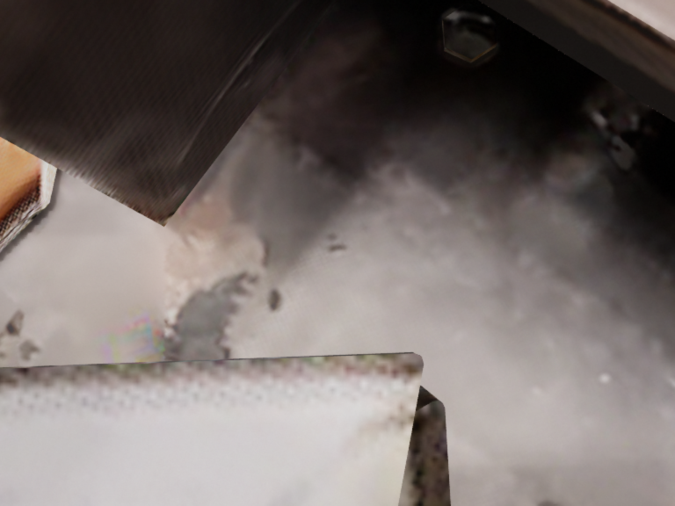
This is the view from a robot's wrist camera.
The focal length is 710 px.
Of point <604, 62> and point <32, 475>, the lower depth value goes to point <32, 475>.
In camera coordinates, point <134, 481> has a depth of 0.08 m.
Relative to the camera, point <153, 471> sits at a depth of 0.08 m.
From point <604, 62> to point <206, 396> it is 0.07 m.
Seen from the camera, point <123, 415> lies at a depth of 0.08 m.
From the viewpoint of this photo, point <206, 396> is 0.08 m away.
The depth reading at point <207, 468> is 0.08 m.
